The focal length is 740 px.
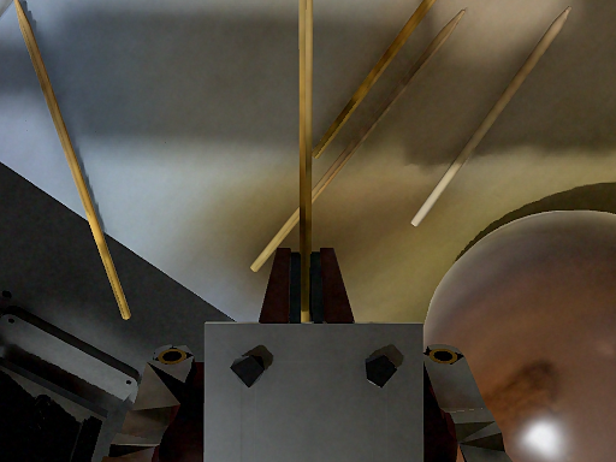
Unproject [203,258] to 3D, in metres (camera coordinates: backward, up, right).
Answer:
(-0.347, -0.013, -0.049)

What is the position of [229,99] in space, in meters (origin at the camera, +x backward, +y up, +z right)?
(-0.304, 0.054, -0.033)

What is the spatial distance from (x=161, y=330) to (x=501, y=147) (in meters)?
0.586

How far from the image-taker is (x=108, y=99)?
30.4 cm

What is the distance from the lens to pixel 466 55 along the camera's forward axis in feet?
0.968

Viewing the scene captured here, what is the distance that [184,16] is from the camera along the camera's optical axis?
0.285 meters

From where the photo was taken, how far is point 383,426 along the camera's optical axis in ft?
0.298

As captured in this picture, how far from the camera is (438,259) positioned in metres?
0.348

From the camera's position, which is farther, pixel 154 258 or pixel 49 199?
pixel 49 199

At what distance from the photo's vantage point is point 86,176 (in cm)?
32.3

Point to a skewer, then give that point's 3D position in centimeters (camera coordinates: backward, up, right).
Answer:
(307, 206), at (-21.3, 0.7, 0.0)

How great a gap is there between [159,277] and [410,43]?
0.549 metres

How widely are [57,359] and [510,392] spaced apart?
2.245 feet

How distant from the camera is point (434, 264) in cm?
35.0

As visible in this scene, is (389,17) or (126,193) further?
(126,193)

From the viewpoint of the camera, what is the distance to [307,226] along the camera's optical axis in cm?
21.5

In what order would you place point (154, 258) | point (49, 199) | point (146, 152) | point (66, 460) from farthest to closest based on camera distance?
point (66, 460), point (49, 199), point (154, 258), point (146, 152)

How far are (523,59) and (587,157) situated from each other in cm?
5.6
